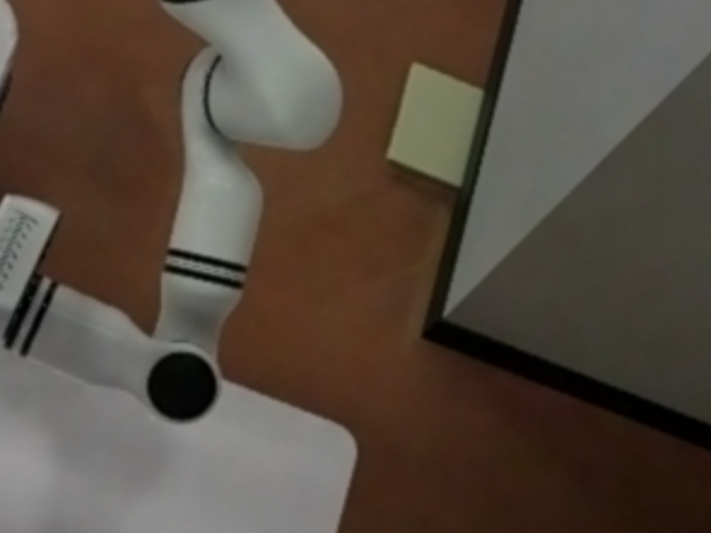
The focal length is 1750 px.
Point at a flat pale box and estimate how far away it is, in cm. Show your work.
Location: (444, 104)
Edges: (398, 116), (474, 137)
Apparent span = √((474 − 398)² + (137 − 116)²) = 79 px
Real span ≈ 12.2 cm
Depth = focal length × real span / apparent span = 1750 × 12.2 / 79 = 270.3 cm
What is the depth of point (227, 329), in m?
2.430
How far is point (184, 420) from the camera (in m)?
1.209
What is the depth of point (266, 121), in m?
1.201
